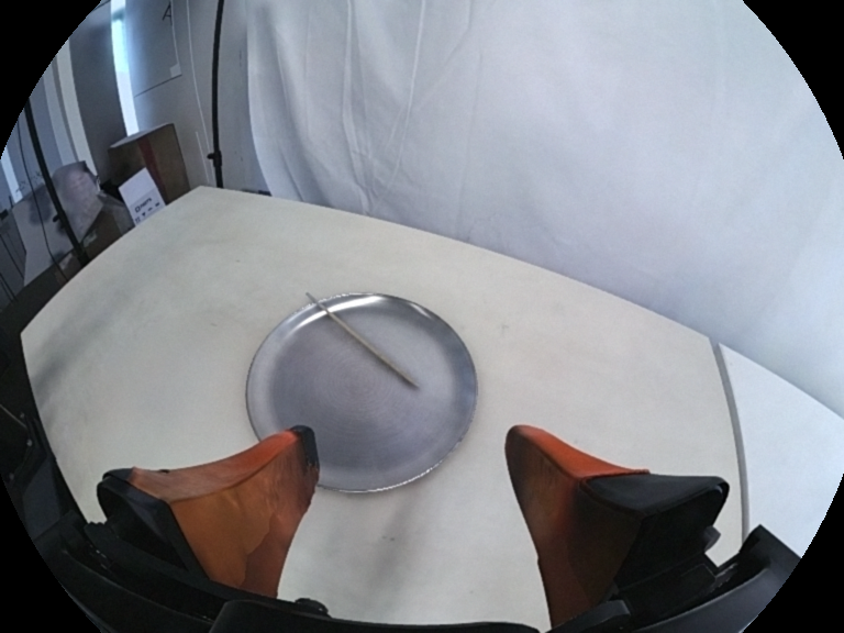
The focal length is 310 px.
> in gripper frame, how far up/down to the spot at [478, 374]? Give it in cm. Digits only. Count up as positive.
-5.7
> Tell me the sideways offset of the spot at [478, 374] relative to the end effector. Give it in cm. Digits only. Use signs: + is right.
+7.0
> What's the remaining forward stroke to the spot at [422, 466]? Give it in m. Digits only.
0.155
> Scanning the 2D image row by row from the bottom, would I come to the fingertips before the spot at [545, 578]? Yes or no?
no
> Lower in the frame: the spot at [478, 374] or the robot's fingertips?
the robot's fingertips
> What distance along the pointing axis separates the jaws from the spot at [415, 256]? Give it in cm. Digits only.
43.0
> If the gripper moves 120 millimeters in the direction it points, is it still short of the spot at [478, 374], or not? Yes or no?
yes
